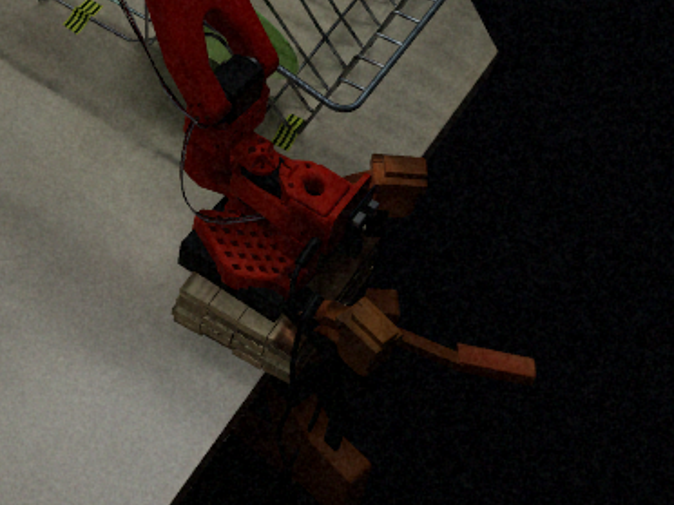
How far does the metal dish rack at (x=397, y=53) lie from the point of view of this shot (meters)? Round it. 1.5
Tell me the distance from the camera to point (x=211, y=165). Answer in meters. Round it. 1.4
Are the camera and point (x=118, y=480) separated by more than 3 meters? No.
How far into the scene is point (x=57, y=127), counting from the camera (meters)? Round it. 1.6
